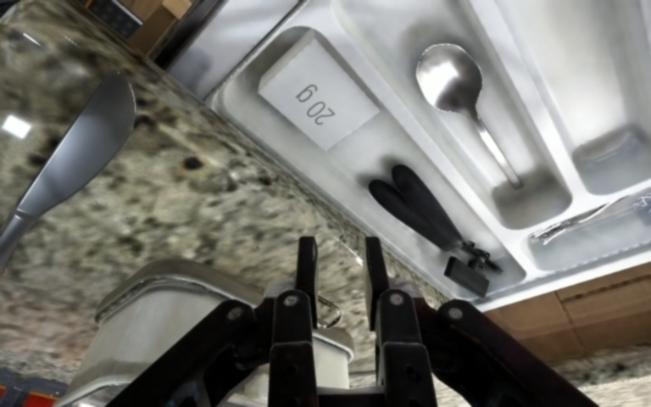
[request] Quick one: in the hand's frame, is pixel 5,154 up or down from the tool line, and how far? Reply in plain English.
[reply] The up/down offset of pixel 5,154 from the tool axis, in the tool frame, is 4.2cm up.
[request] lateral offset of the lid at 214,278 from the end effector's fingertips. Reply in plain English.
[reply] To line the gripper up with the lid at 214,278, it needs to move 7.6cm to the left.
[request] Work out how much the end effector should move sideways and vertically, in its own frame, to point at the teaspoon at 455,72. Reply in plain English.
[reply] To center the teaspoon at 455,72 on the tool axis, the gripper moves 8.1cm to the right and 6.4cm up.
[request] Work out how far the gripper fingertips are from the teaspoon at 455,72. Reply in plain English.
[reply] The teaspoon sits 15.6cm from the gripper's fingertips.
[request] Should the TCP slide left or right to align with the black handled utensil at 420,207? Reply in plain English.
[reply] To grasp the black handled utensil at 420,207, the jaws have to slide right.
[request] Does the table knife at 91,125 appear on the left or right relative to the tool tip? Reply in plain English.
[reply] To bring the tool in line with the table knife, nudge it left.
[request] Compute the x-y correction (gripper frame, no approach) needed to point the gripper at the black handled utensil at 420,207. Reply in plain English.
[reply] Aligning the claw with the black handled utensil at 420,207 in the tool frame takes 7.7cm to the right and 5.3cm down.
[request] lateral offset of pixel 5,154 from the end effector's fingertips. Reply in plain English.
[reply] I need to move sideways to line up with pixel 5,154, and the move is 15.1cm to the left.
